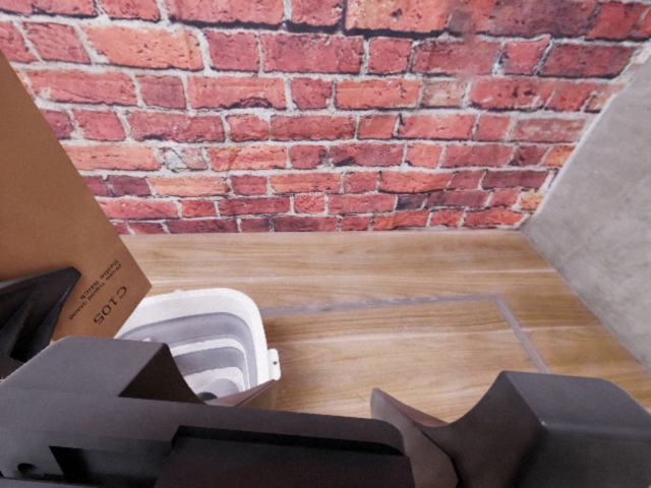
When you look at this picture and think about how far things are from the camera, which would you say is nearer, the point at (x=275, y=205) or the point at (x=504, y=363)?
point at (x=504, y=363)
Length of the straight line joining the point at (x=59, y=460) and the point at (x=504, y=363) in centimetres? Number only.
70.1
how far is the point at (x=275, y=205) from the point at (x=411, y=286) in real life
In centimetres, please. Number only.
41.4
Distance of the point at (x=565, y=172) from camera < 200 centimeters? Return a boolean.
true
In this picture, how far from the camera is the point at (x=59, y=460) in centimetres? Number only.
3.7
